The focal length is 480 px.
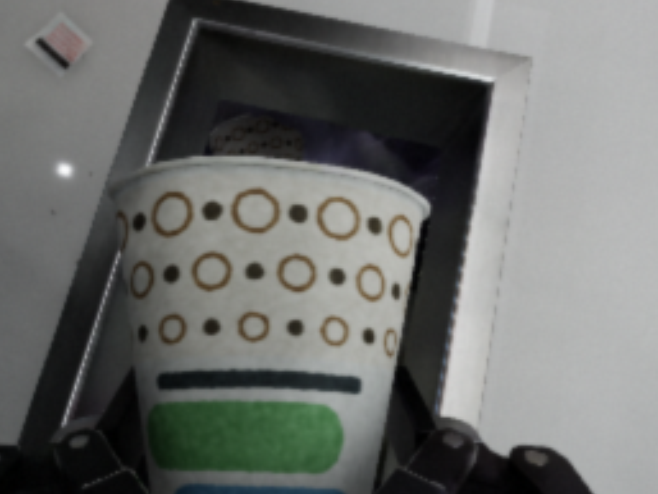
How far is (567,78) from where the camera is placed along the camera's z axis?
25.1 centimetres

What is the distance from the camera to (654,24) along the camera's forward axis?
0.262 metres

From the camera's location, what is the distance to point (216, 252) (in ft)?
0.451

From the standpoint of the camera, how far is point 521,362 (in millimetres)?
220

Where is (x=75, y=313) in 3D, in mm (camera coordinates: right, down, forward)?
(-118, 30, 203)

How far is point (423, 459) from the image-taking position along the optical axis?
0.120m

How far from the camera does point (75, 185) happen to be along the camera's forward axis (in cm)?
21.6

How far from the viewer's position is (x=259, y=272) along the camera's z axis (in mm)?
139

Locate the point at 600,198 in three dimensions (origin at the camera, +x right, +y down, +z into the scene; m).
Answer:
(0.119, -0.023, 0.239)

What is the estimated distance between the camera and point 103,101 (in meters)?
0.227

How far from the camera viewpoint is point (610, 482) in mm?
213

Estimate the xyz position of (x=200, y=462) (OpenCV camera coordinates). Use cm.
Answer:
(-3.6, 5.6, 12.3)
